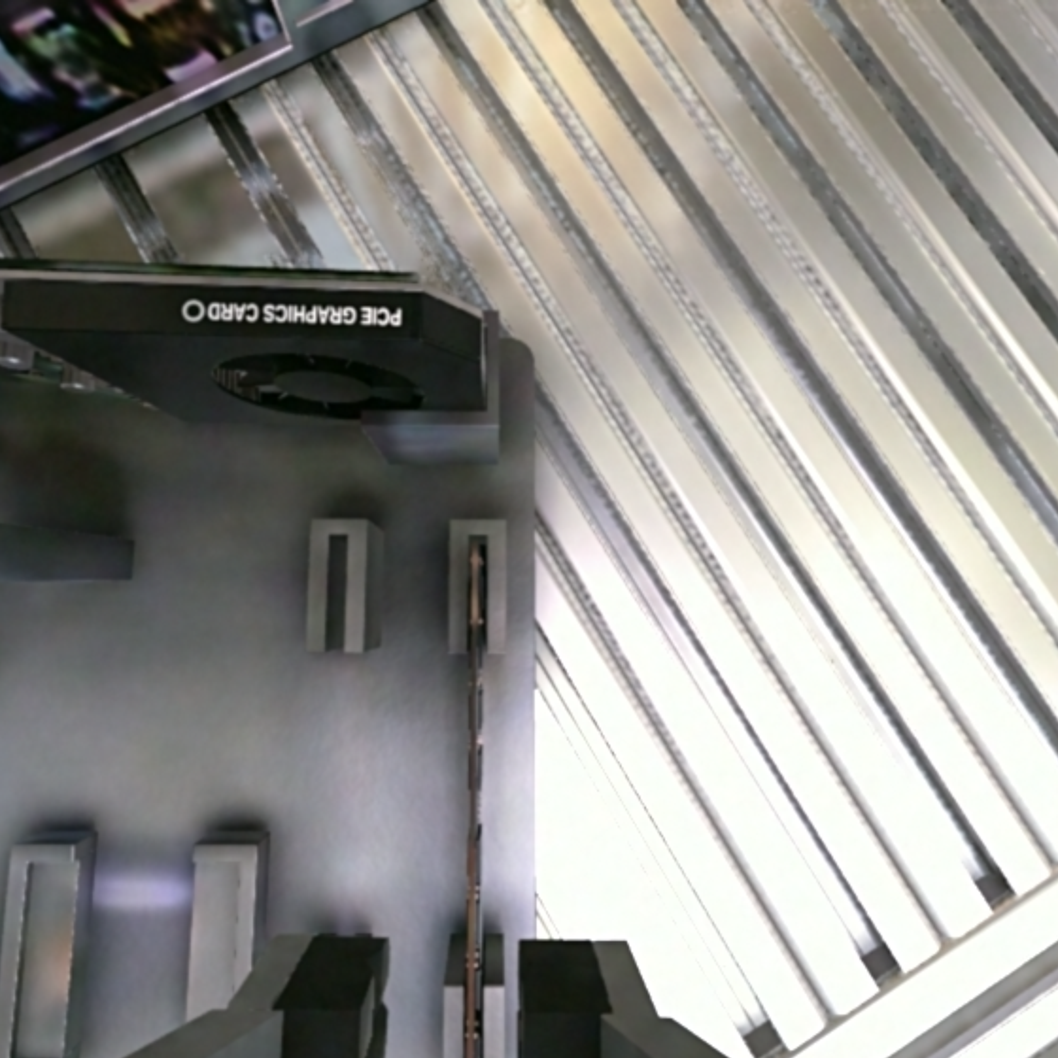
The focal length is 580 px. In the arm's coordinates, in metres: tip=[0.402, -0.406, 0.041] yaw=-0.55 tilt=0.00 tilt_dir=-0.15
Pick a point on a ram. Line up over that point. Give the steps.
Ram: pixel (473, 879)
Where the gripper would land: (471, 834)
Gap right in the image ≈ 0.001 m
Gap up in the image ≈ -0.010 m
Image right, in the arm's axes = (cos(yaw), sin(yaw)) = (cos(-0.55), sin(-0.55)) = (0.853, -0.523)
Image up, in the arm's axes = (-sin(yaw), cos(yaw)) = (0.523, 0.853)
Move = gap right × image right + gap up × image up = 0.001 × (0.853, -0.523) + (-0.010) × (0.523, 0.853) = (-0.004, -0.009) m
Goal = tip + move = (0.402, -0.406) + (-0.004, -0.009) = (0.398, -0.415) m
Distance to move = √((-0.004)² + (-0.009)²) = 0.010 m
Lined up to begin with (within 0.02 m)? 0.010 < 0.02, so yes
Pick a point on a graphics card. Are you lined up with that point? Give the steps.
Graphics card: pixel (429, 361)
Where the gripper would land: (471, 834)
Gap right in the image ≈ -0.008 m
Gap up in the image ≈ 0.097 m
Image right, in the arm's axes = (cos(yaw), sin(yaw)) = (cos(-0.55), sin(-0.55)) = (0.853, -0.523)
Image up, in the arm's axes = (-sin(yaw), cos(yaw)) = (0.523, 0.853)
Move = gap right × image right + gap up × image up = -0.008 × (0.853, -0.523) + 0.097 × (0.523, 0.853) = (0.044, 0.087) m
Goal = tip + move = (0.402, -0.406) + (0.044, 0.087) = (0.446, -0.319) m
Distance to move = √(0.044² + 0.087²) = 0.097 m
Lined up (within 0.02 m)? 0.097 ≥ 0.02, so no
